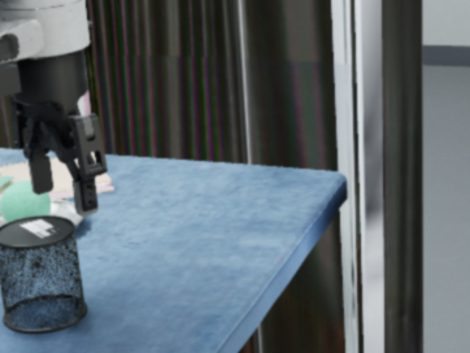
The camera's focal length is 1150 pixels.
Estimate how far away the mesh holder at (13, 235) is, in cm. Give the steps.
True size ≈ 12.6 cm
Opposite edges: (34, 216), (47, 333)
Size in the image = √((47 − 34)² + (333 − 216)²) = 118 px
Depth = focal length × true size ÷ size in the image = 1150 × 12.6 ÷ 118 = 122.8 cm
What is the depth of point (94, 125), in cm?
110.4
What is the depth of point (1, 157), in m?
1.713
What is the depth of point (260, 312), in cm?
123.7
